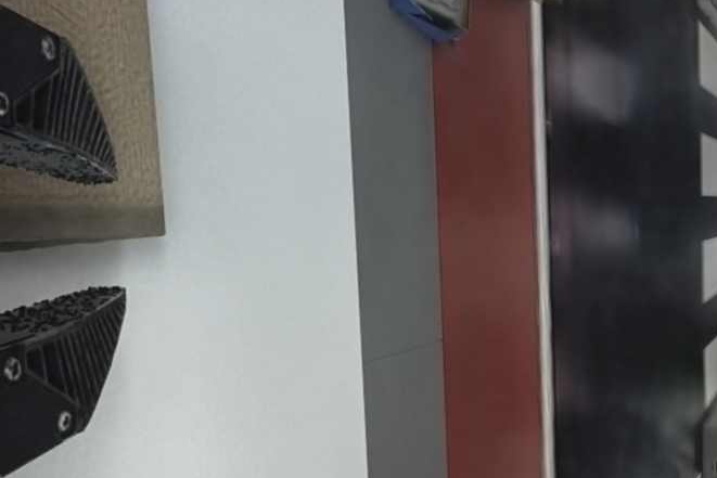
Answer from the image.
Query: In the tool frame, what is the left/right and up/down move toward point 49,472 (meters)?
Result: Left by 0.026m, down by 0.080m
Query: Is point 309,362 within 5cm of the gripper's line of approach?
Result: No
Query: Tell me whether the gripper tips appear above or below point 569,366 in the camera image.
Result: Above
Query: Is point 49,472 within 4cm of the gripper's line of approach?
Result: No
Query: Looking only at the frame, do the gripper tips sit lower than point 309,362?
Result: No
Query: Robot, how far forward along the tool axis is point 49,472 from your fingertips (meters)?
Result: About 0.010m
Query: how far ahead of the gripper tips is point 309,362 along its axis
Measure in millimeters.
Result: About 122mm
